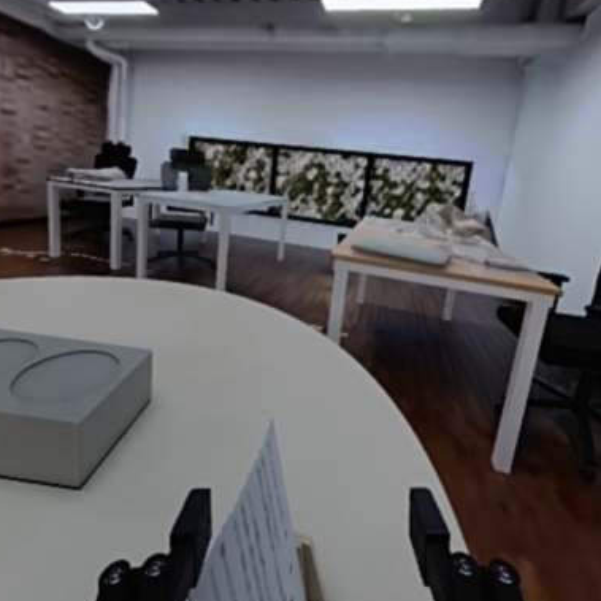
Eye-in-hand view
1. How far does the point at (164, 597) lie from the point of view of this shot?
(A) 10.8cm
(B) 3.1cm
(C) 1.6cm
(D) 5.8cm
(A) 10.8cm
2. How far does the point at (319, 471) lie from the point of view of this shot?
(A) 99.4cm
(B) 61.5cm
(C) 38.1cm
(C) 38.1cm
3. How far does the point at (62, 421) lie from the point of view of this shot?
(A) 199.8cm
(B) 31.7cm
(C) 58.6cm
(D) 108.2cm
(B) 31.7cm
4. How far does the point at (271, 558) lie from the point of view of this shot?
(A) 30.8cm
(B) 21.0cm
(B) 21.0cm
5. How far does the point at (197, 565) lie from the point of view of this shot?
(A) 12.7cm
(B) 23.5cm
(A) 12.7cm
6. How far does the point at (13, 452) lie from the point of view of this shot?
(A) 9.1cm
(B) 4.7cm
(C) 17.4cm
(D) 33.4cm
(D) 33.4cm
